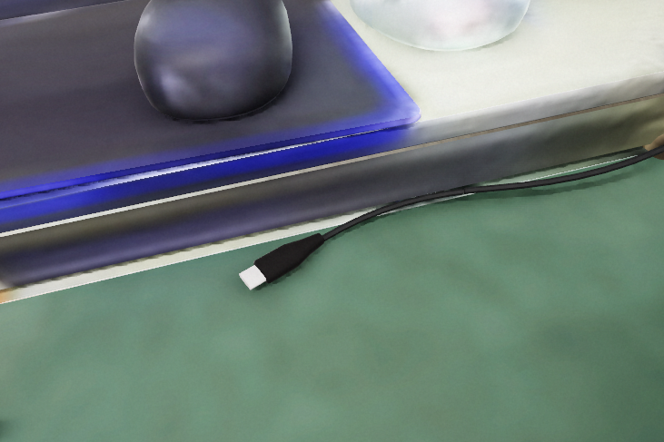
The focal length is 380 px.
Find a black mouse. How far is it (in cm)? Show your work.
Pixel: (236, 63)
Edge pixels: (134, 44), (292, 44)
Apparent size = 292 − 134 = 158 px
Actual size ≈ 5.6 cm
Distance from the camera = focal length × actual size / apparent size = 380 × 5.6 / 158 = 13.5 cm
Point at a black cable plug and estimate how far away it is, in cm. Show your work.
Pixel: (274, 270)
Edge pixels: (243, 282), (323, 237)
Apparent size = √((323 − 243)² + (282 − 237)²) = 92 px
Actual size ≈ 3.6 cm
Distance from the camera = focal length × actual size / apparent size = 380 × 3.6 / 92 = 14.9 cm
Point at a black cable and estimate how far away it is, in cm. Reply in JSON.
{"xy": [352, 222], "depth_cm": 15.2}
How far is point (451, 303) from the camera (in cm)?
13.1
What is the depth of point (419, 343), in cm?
12.3
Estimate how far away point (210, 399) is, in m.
0.117
